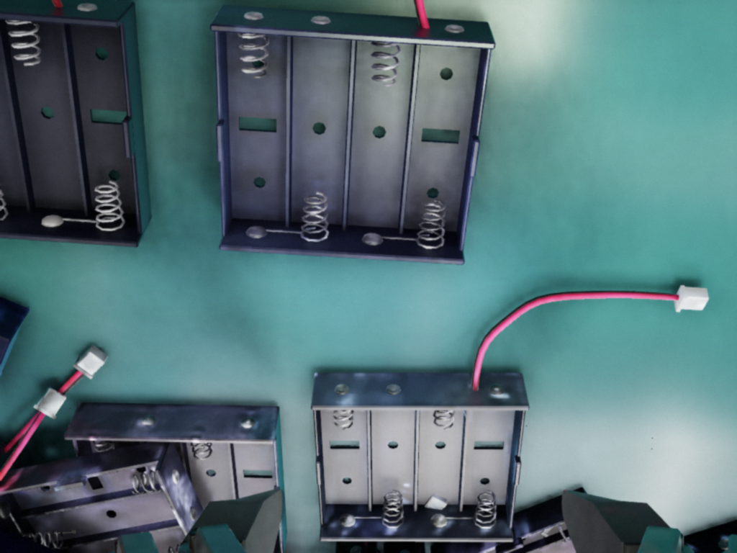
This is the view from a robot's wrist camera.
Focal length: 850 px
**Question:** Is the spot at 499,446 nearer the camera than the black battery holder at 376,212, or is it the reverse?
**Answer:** black battery holder at 376,212

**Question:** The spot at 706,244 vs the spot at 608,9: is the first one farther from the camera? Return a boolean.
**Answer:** True

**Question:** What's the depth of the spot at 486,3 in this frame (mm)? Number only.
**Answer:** 198

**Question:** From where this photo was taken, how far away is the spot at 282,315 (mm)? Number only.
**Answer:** 248

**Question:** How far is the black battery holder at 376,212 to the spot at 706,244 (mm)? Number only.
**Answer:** 90

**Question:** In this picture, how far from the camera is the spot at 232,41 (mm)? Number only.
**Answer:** 202

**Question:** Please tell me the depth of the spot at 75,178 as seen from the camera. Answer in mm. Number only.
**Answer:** 223

